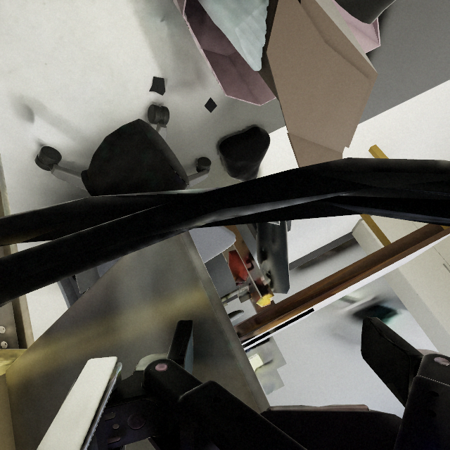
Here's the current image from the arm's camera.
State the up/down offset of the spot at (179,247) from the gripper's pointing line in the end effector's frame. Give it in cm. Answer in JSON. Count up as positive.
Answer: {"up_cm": 4.0}
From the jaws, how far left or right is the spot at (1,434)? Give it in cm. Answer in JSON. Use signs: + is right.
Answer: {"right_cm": -22.6}
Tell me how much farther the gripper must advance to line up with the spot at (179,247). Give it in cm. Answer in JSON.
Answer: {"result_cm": 0.6}
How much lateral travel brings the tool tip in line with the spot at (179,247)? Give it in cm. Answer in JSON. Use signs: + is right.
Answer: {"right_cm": -5.1}
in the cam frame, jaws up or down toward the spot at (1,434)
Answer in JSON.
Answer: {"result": "down"}
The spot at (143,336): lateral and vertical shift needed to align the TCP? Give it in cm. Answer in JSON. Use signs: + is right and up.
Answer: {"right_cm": -7.4, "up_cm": -1.3}
